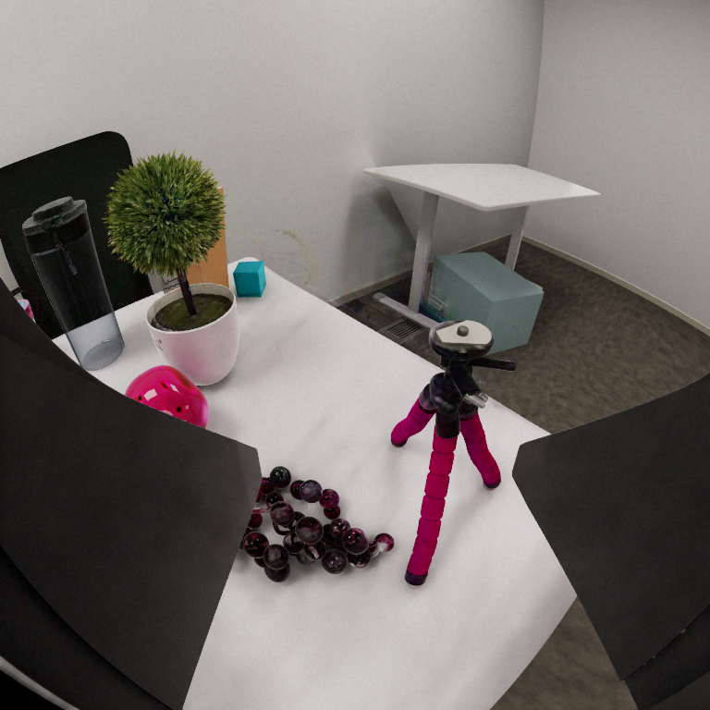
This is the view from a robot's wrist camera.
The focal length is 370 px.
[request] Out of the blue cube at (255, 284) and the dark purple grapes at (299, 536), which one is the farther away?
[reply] The blue cube
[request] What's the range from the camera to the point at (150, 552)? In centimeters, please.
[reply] 4.2cm
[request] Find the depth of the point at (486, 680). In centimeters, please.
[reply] 16.8cm
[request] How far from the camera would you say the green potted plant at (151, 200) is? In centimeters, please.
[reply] 23.5cm
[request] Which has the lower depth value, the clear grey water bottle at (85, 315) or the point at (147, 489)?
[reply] The point at (147, 489)
